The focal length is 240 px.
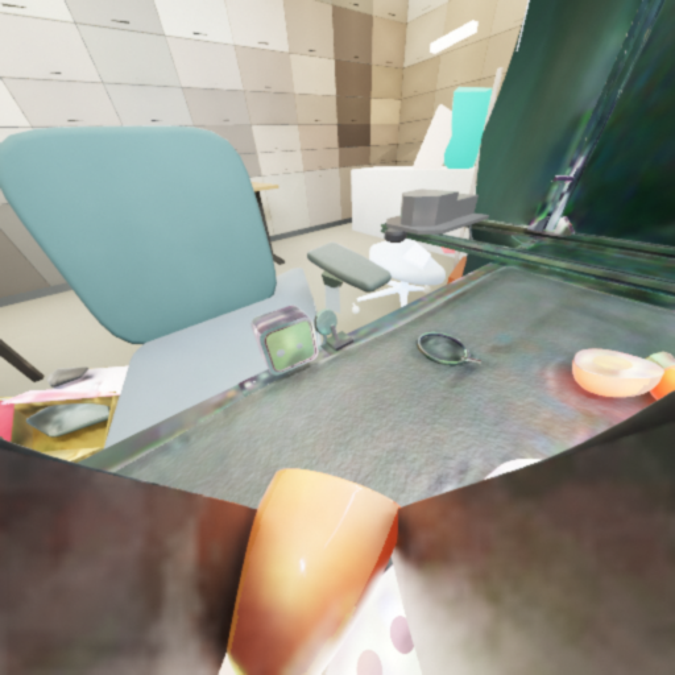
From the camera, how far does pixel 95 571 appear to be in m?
0.022

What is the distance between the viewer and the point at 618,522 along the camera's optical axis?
14mm

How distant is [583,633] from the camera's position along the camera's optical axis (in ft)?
0.053

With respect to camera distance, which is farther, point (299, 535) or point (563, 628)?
point (299, 535)

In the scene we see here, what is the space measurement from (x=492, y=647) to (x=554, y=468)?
0.024 metres

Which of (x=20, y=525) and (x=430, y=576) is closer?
(x=20, y=525)

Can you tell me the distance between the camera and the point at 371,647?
0.276 feet

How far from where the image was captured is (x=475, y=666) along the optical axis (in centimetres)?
2.8

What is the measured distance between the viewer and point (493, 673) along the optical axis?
2.5cm

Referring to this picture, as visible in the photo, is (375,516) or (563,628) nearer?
(563,628)

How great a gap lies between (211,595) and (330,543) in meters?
0.022

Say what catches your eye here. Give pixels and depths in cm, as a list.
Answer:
- dark ring [466,350]: 23.5 cm

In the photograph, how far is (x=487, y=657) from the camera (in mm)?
26

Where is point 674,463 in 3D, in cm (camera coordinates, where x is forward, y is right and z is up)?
(1.2, 1.7, -0.6)

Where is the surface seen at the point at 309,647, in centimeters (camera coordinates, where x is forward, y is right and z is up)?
(4.3, -0.5, -5.7)

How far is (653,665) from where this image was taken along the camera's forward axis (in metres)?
0.013

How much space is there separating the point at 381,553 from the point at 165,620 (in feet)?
0.134
